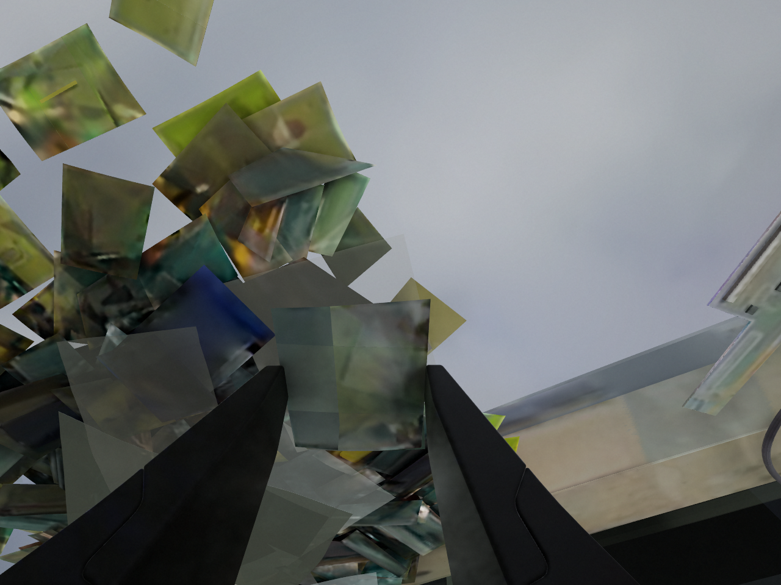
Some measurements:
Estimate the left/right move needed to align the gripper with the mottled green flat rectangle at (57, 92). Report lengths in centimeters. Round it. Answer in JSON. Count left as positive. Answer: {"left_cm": 10}
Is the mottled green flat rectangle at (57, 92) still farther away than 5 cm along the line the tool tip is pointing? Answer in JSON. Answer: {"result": true}
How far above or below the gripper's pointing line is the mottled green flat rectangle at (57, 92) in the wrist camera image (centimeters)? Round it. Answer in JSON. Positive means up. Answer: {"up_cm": 7}
